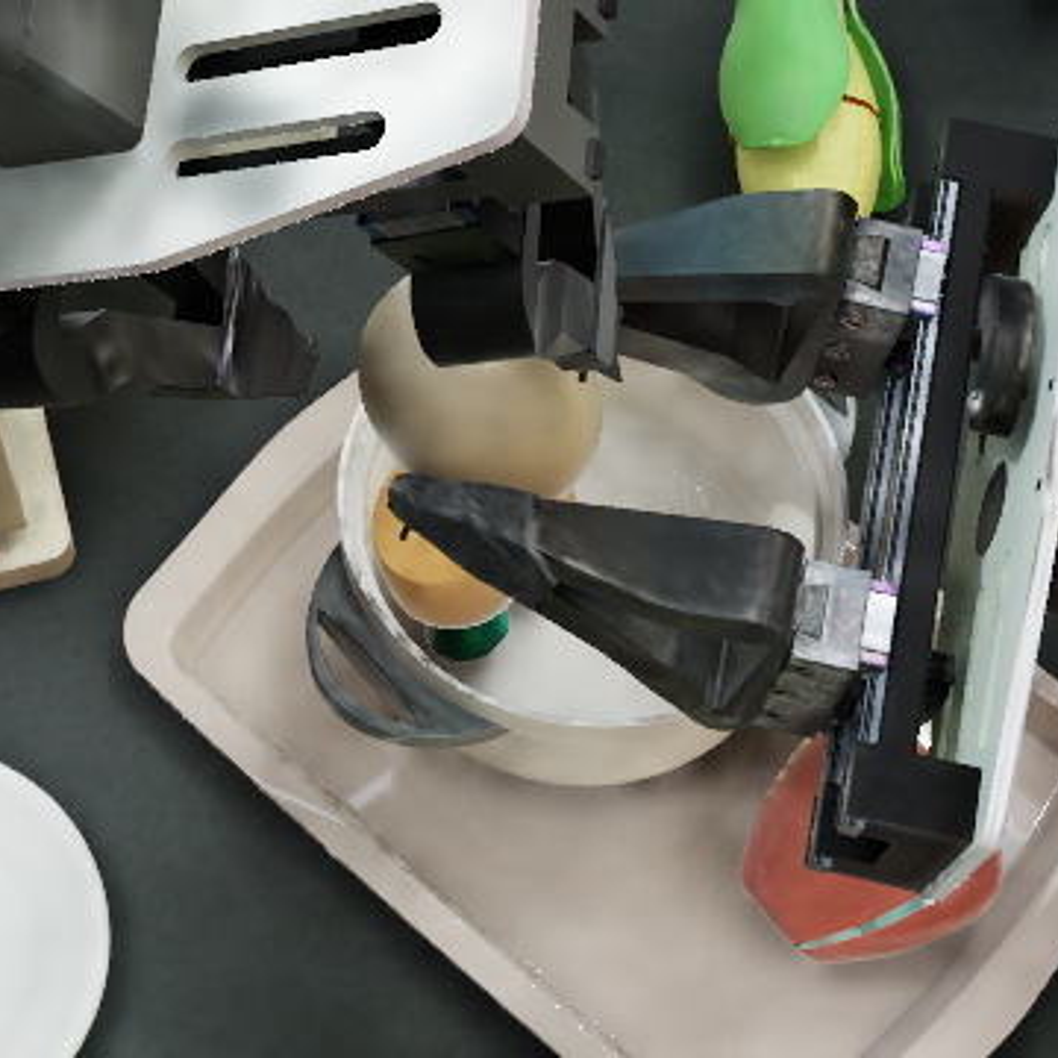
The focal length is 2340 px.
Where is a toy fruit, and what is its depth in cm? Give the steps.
Position in the image: (897, 938)
Opposite edges: (821, 963), (1002, 876)
Span in the image = sqrt((1002 - 821)**2 + (963 - 876)**2) = 201 px
Actual span ~ 4.4 cm
Depth = focal length * actual span / span in the image = 2340 * 4.4 / 201 = 51.2 cm
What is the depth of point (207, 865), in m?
0.564
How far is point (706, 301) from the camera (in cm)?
47.5
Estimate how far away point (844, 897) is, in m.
0.512
